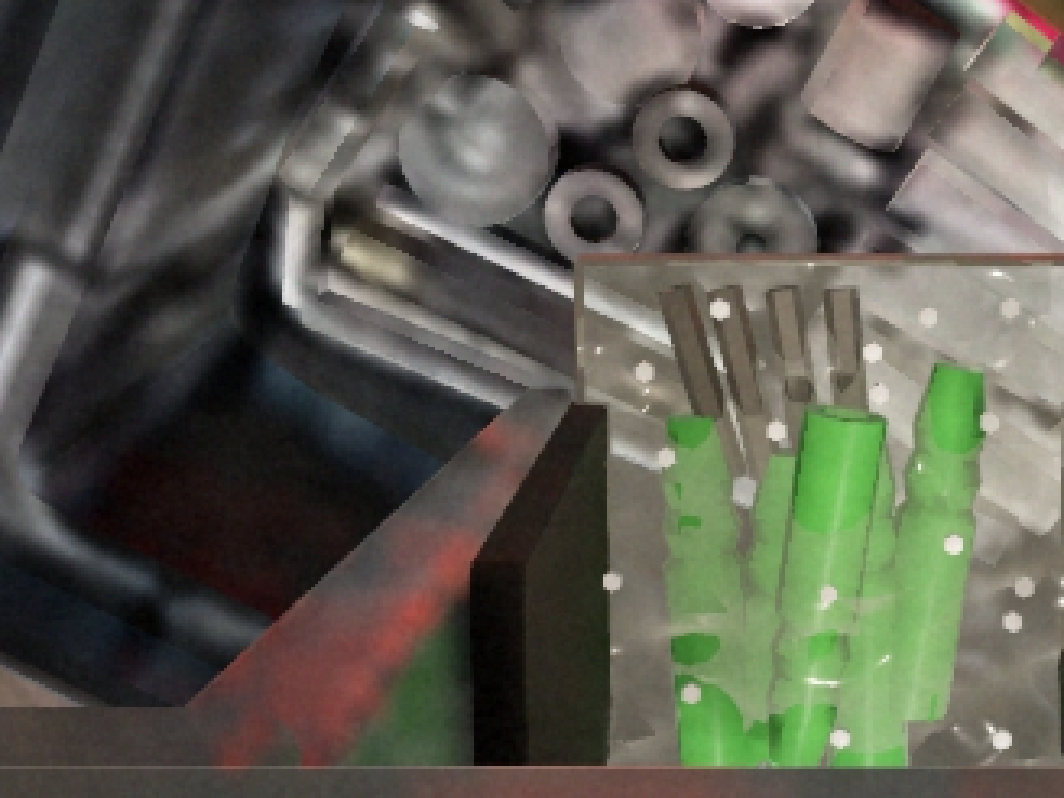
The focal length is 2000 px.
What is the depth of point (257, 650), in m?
0.092
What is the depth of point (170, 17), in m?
0.155
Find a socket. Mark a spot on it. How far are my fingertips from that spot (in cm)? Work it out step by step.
Where the fingertips would meet: at (831, 569), depth ≈ 16.4 cm
Socket: at (909, 53), depth ≈ 18.4 cm
Forward = object depth - fingertip depth = 18.4 - 16.4 = 2.0 cm
Right of the fingertips ≈ 0.7 cm
Down from the fingertips ≈ -4.5 cm
Distance = sqrt(forward^2 + right^2 + down^2) = sqrt(2.0^2 + 0.7^2 + (-4.5)^2) = 5.0 cm
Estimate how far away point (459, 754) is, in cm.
10.7
